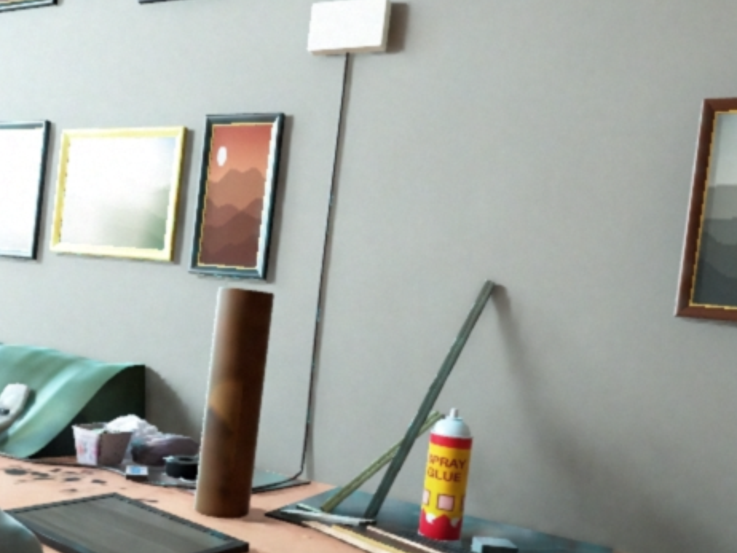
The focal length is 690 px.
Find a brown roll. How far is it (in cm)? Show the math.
Location: (224, 384)
Endpoints: (220, 517), (246, 290)
Size in pixels = √((246 - 220)² + (517 - 290)²) = 228 px
True size ≈ 44.6 cm
Distance = focal length × true size / size in pixels = 690 × 44.6 / 228 = 135.0 cm
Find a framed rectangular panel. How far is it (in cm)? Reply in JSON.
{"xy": [122, 521], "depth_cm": 120.7}
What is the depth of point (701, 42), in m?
1.40
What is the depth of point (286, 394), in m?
1.80
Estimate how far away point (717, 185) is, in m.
1.38
